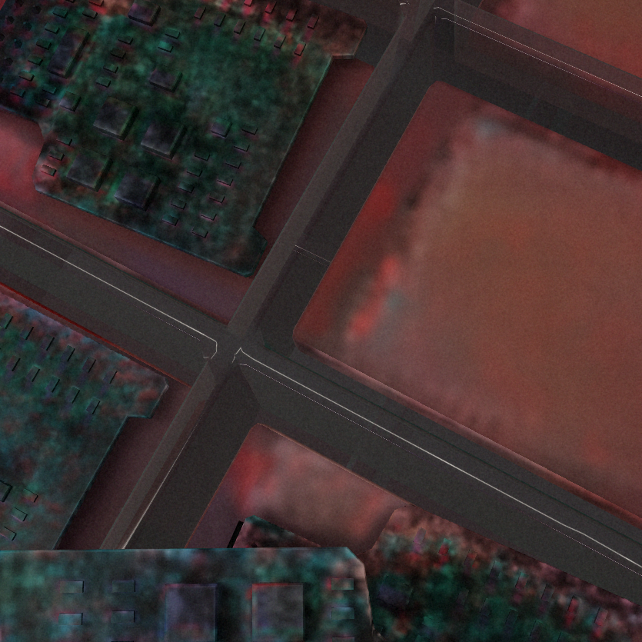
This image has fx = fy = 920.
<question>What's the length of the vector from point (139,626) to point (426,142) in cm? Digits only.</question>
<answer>10.6</answer>
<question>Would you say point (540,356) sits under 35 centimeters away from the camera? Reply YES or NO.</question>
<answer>YES.</answer>
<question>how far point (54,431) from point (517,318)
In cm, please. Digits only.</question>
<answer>8.4</answer>
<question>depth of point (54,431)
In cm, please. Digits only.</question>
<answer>15.8</answer>
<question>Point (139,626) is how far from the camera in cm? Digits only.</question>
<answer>10.5</answer>
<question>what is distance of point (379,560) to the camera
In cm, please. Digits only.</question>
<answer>15.0</answer>
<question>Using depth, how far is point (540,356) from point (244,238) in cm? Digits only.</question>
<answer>5.7</answer>
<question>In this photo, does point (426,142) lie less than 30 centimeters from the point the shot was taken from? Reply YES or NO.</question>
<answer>YES.</answer>
